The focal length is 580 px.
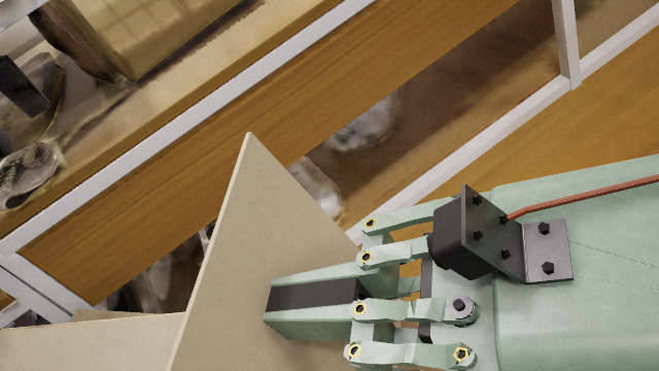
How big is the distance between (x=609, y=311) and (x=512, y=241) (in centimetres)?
4.2

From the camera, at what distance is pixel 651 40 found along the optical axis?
3.587ft

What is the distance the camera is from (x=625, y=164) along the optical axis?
23.8 centimetres

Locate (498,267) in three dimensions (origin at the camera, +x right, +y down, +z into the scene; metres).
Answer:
(0.062, 0.030, 0.215)

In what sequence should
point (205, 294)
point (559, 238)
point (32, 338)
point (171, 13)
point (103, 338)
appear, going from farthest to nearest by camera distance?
point (171, 13) > point (32, 338) > point (103, 338) > point (205, 294) > point (559, 238)

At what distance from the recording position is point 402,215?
0.279 m

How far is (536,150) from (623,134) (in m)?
0.140

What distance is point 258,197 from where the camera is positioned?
30.3cm

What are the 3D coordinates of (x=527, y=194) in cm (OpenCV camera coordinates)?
(8.5, 0.4, 24.9)

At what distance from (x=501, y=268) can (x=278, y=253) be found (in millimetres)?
129

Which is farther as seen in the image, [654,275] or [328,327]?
[328,327]

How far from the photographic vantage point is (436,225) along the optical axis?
22.6cm

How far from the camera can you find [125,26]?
76.5cm

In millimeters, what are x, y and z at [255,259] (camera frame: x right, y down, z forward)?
(-37, 37, 290)

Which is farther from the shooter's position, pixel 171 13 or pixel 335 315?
pixel 171 13

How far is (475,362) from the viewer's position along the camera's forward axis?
0.724 feet

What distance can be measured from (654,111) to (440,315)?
3.036ft

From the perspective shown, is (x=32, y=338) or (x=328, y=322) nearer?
(x=328, y=322)

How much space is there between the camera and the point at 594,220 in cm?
22.7

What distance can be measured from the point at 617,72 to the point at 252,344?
1023 millimetres

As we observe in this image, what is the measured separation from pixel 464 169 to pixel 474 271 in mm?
872

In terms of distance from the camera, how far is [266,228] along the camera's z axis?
0.992 feet

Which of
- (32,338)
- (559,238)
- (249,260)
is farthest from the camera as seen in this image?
(32,338)
